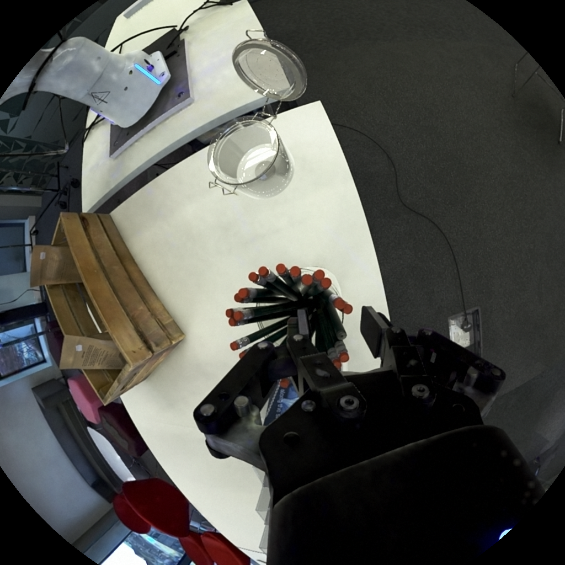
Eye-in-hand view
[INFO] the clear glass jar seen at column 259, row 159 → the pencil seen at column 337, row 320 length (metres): 0.274
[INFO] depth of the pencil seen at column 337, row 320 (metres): 0.177
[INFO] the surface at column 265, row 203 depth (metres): 0.336
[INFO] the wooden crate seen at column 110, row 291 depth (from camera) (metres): 0.326
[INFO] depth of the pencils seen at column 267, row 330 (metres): 0.205
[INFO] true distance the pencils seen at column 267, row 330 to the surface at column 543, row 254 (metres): 1.559
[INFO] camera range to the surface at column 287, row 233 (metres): 0.334
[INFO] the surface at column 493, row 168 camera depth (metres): 0.733
